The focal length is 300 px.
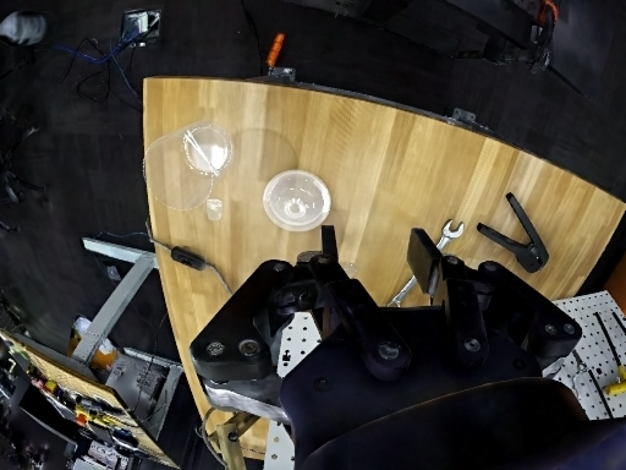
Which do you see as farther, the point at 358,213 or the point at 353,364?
the point at 358,213

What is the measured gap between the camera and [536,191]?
376mm

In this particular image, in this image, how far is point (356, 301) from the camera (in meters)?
0.090

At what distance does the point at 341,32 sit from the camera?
2.831 ft

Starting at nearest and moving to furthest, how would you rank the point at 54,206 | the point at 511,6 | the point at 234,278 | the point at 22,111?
1. the point at 511,6
2. the point at 234,278
3. the point at 22,111
4. the point at 54,206

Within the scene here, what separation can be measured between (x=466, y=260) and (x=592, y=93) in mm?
367

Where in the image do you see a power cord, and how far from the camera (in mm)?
(193, 260), 458 mm

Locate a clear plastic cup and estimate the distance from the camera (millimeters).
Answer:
(185, 179), 362 millimeters

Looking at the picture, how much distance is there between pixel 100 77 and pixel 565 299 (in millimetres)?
1783

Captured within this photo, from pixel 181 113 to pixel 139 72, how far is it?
0.937 meters

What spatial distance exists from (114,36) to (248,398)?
4.647 ft

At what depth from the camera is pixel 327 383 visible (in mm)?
70

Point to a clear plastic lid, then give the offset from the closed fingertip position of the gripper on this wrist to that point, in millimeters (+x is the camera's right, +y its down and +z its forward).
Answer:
[285, 203], offset (-70, -44, 216)

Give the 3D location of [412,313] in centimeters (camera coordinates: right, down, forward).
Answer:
(3.4, 2.7, 9.5)

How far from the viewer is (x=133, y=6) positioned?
777 mm

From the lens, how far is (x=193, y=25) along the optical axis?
0.845 meters

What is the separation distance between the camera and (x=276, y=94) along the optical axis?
333 millimetres

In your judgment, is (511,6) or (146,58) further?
(146,58)

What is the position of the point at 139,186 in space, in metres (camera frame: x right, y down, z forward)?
(-0.815, -0.227, 1.216)

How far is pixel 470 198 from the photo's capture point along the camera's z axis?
39.3 centimetres
